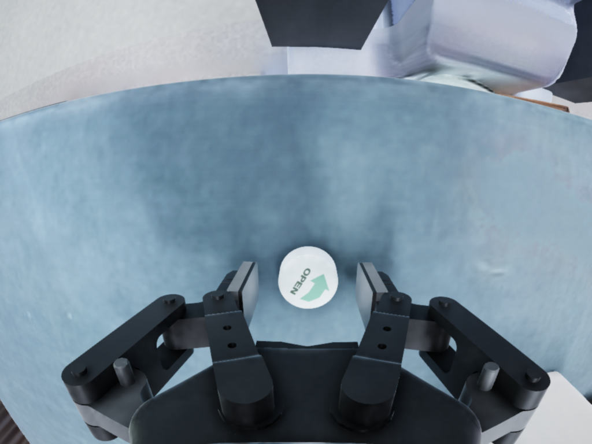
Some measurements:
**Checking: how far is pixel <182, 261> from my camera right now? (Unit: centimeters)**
Maybe 17.3cm.

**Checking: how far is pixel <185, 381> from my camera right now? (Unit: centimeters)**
Maybe 6.8cm.

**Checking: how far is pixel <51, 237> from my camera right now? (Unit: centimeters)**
Maybe 17.4cm.

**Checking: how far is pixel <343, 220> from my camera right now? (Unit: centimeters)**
Maybe 16.4cm.

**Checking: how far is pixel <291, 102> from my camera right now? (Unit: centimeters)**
Maybe 15.0cm.

